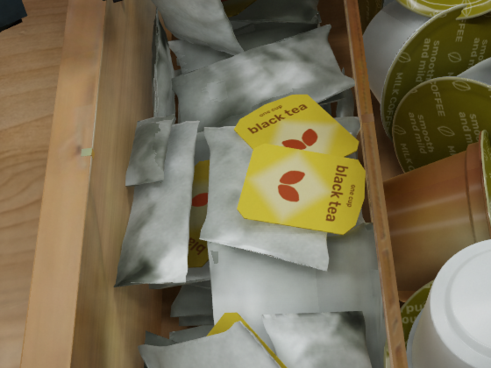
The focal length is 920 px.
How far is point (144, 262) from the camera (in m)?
0.231
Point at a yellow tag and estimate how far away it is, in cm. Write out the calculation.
Location: (278, 175)
Edge pixels: (244, 179), (363, 200)
Size in the image = √((363 − 244)² + (200 − 179)²) = 121 px
True size ≈ 3.2 cm
Depth = focal length × true size / size in the image = 920 × 3.2 / 121 = 24.3 cm
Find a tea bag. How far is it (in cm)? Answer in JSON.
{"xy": [151, 226], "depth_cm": 23.9}
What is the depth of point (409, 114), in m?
0.276
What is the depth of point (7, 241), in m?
0.313
